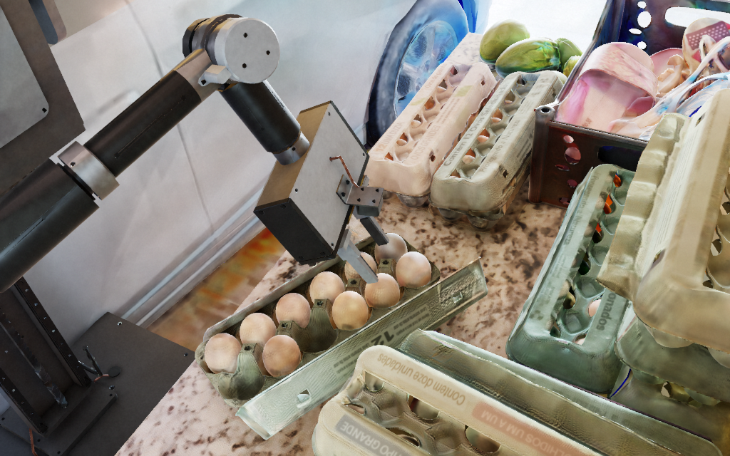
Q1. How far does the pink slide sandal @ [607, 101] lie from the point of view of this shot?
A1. about 99.2 centimeters

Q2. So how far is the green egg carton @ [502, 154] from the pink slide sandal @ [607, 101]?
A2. about 21.2 centimeters

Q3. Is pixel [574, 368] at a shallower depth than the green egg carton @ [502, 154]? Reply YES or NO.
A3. YES

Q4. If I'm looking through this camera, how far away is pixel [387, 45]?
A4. about 223.0 centimeters

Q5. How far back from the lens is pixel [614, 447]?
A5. about 49.4 centimeters

